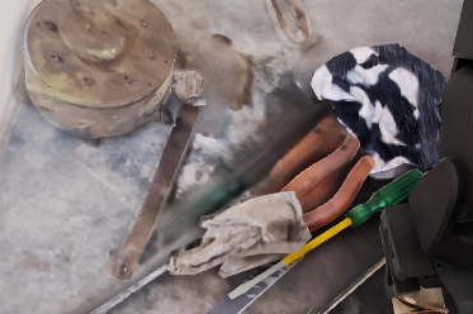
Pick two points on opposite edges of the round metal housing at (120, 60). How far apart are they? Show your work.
Real size ≈ 14.6 cm
Edge pixels: (24, 60), (173, 60)
Size in the image = 173 - 24 = 149 px
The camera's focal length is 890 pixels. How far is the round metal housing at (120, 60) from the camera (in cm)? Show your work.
Distance from the camera = focal length * real size / size in the image = 890 * 14.6 / 149 = 87.2 cm
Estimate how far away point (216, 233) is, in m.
0.857
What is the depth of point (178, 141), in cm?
92.2
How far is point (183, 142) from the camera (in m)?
0.922
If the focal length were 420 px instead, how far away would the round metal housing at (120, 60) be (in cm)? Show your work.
Distance from the camera = focal length * real size / size in the image = 420 * 14.6 / 149 = 41.2 cm
